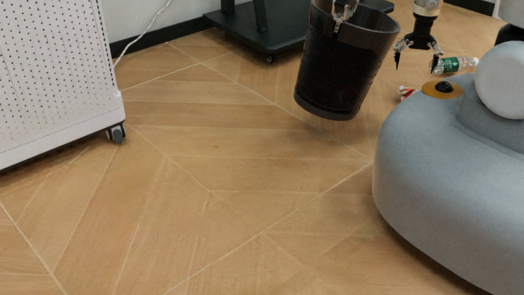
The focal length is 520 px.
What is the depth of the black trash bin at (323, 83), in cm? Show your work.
Real size ≈ 19.2 cm
Edge pixels: (300, 63), (367, 92)
Size in pixels = √((367 − 300)² + (92 − 63)²) = 73 px
Depth = focal length × real size ÷ size in pixels = 520 × 19.2 ÷ 73 = 136.8 cm
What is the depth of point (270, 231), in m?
1.19
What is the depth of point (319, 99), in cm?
134.2
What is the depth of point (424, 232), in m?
1.02
